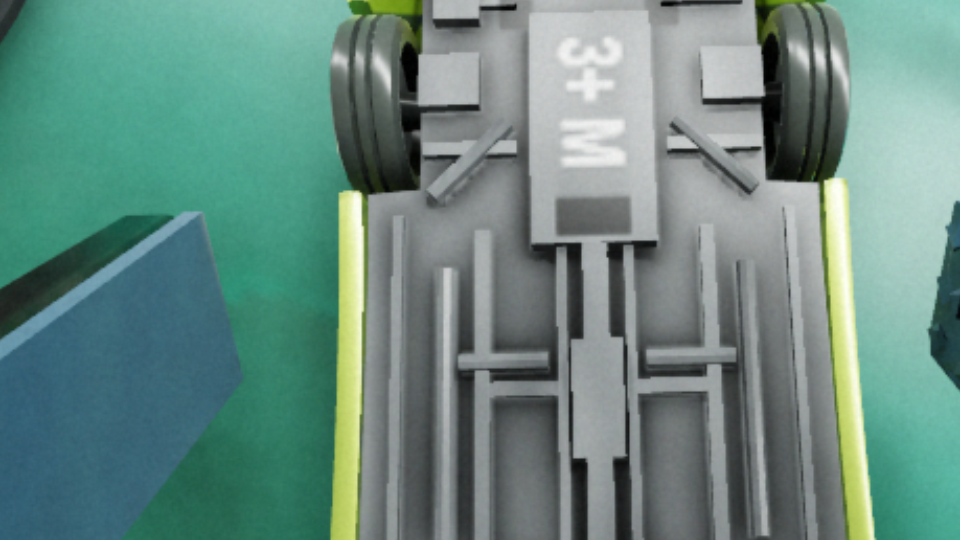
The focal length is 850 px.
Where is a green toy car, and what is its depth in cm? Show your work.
Location: (636, 363)
Endpoints: (336, 398), (861, 398)
Span in the image = 861 - 336 = 525 px
Actual span ≈ 5.3 cm
Distance = focal length * actual span / span in the image = 850 * 5.3 / 525 = 8.6 cm
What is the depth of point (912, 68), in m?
0.132
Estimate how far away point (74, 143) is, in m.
0.130
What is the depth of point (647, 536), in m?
0.084
